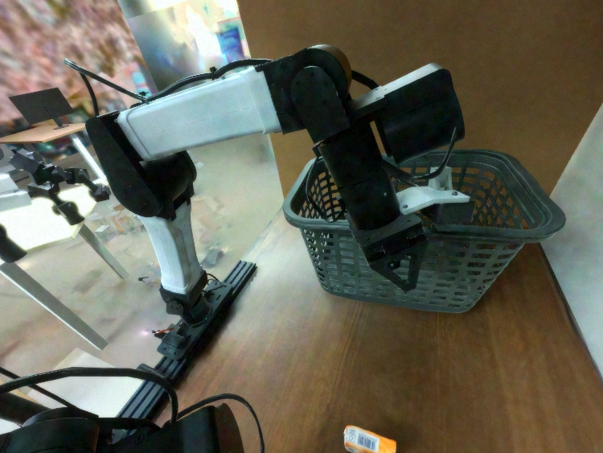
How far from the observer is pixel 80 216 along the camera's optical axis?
1171mm

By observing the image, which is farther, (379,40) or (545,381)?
(379,40)

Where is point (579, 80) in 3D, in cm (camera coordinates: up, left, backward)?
(29.8, -56.6, -48.7)

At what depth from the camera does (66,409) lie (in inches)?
6.79

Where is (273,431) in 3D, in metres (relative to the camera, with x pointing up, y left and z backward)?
(-0.357, 0.048, -0.417)

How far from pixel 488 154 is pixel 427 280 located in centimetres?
31.1

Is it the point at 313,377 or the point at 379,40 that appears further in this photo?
the point at 379,40

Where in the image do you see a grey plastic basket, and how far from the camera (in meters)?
(449,290), 0.459 meters

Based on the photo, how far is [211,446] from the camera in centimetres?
17.5

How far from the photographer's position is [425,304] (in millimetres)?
510

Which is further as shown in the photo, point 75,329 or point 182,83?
point 75,329

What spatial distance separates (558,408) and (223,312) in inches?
26.06

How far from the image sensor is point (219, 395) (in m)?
0.302

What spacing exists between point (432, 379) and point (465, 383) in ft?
0.178

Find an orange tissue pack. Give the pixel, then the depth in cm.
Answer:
(363,447), 34.6 cm

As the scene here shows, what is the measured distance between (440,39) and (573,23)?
0.219 m

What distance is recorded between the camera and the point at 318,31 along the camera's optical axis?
593mm

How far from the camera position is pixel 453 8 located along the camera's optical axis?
0.487 meters

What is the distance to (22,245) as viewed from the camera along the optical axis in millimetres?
1078
